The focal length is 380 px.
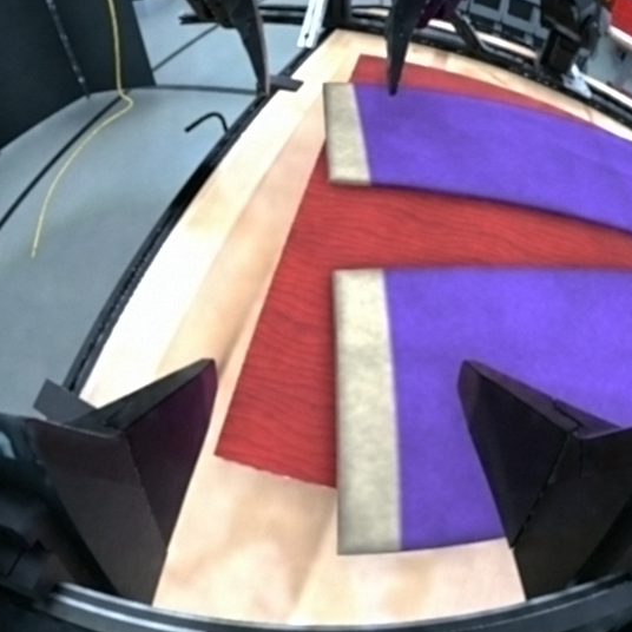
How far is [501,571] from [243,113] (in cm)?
46.8

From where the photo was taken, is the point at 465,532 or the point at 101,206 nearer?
the point at 465,532

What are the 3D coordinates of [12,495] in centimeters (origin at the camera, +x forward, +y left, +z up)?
(4.0, 4.7, -2.7)

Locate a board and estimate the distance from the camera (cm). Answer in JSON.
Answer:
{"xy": [288, 421], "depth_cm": 14.9}

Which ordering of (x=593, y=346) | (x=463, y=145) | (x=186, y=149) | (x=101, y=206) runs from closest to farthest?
1. (x=593, y=346)
2. (x=463, y=145)
3. (x=101, y=206)
4. (x=186, y=149)

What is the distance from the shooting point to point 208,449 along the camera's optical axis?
0.700 ft

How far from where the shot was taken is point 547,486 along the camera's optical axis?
63 mm

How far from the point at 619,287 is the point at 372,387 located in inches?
6.79

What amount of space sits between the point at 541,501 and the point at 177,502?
3.30 inches

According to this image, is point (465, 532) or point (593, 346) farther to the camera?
point (593, 346)

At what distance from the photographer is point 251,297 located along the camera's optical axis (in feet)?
0.861

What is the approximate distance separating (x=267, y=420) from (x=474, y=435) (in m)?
0.084

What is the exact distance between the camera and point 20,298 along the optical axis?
1219 mm

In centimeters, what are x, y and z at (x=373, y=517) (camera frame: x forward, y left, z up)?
(12.8, -2.2, -7.5)

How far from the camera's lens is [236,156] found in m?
0.335

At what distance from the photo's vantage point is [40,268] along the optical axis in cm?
128.6

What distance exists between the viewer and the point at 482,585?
0.571 ft

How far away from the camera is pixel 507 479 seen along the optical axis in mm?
77
